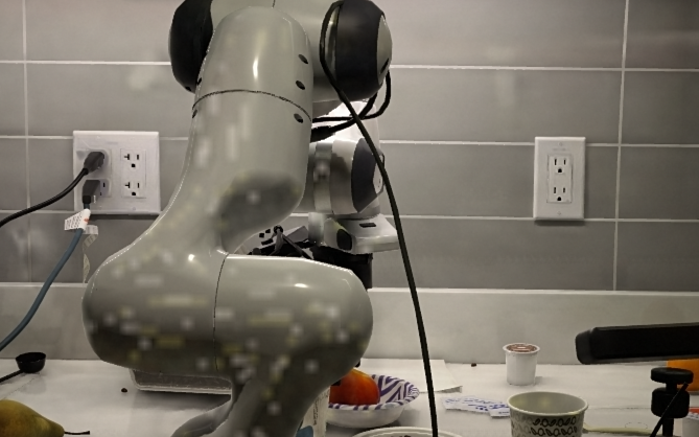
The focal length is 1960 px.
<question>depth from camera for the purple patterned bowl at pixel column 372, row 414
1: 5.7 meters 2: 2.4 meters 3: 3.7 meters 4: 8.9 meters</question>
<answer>2</answer>
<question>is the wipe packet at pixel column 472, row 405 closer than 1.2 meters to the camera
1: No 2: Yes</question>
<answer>1</answer>
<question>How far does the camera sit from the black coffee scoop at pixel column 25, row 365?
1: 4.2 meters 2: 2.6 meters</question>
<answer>2</answer>
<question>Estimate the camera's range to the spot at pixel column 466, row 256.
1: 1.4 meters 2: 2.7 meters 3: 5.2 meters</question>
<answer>2</answer>
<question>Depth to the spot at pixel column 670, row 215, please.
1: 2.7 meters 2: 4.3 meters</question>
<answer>1</answer>
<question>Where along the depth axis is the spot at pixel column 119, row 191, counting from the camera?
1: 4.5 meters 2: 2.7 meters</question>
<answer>2</answer>
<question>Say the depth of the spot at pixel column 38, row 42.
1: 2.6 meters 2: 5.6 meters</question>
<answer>1</answer>
